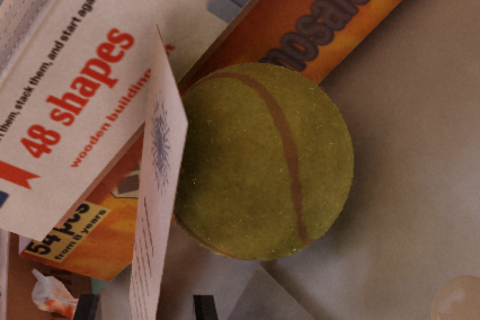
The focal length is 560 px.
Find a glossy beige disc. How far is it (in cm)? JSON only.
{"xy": [468, 305], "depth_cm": 12.3}
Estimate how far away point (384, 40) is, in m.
0.191
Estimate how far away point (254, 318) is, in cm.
19.2
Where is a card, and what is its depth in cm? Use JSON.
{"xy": [165, 129], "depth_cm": 15.7}
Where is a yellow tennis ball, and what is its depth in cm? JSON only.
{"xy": [275, 156], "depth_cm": 14.7}
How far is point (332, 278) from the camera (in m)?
0.174
